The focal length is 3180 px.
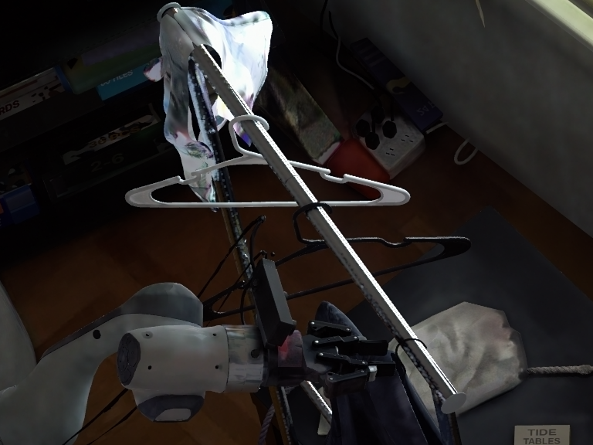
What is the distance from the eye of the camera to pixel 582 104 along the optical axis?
576.9 centimetres

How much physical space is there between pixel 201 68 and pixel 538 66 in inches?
57.48

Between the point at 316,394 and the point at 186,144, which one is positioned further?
the point at 316,394

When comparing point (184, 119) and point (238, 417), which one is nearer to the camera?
point (184, 119)

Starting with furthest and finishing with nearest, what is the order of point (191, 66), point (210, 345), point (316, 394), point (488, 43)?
point (488, 43) → point (316, 394) → point (191, 66) → point (210, 345)

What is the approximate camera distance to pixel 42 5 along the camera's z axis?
5.985 m

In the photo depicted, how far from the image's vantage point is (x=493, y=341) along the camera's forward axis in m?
5.519

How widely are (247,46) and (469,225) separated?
108.1 centimetres

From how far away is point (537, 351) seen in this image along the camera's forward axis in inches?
217.28

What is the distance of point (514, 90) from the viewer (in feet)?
19.586

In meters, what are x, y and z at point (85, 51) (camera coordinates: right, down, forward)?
(-0.393, -0.318, 5.918)

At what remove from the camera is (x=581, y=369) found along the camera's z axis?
5.471 m

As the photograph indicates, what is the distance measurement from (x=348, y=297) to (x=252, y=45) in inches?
59.95

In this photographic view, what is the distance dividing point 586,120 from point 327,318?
60.39 inches

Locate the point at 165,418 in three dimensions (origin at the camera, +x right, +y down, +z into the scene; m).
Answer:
(-0.172, 0.257, 4.173)

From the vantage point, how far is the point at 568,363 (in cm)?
549.6

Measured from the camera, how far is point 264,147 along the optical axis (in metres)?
4.370
